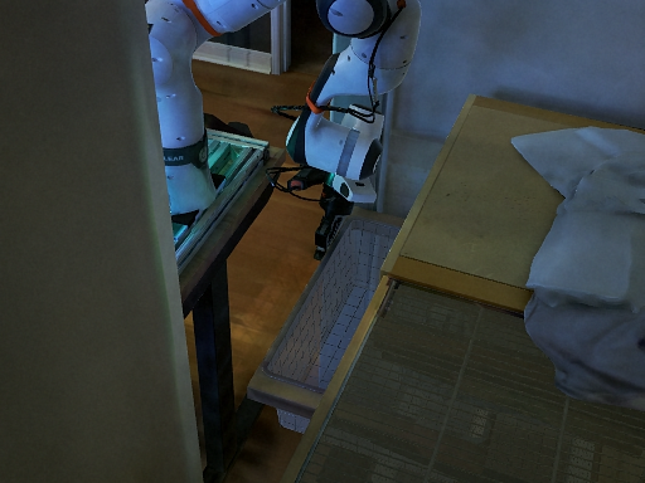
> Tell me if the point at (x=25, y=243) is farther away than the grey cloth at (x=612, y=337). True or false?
false
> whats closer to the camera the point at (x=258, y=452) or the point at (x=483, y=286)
the point at (x=483, y=286)
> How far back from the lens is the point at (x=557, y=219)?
123.2cm
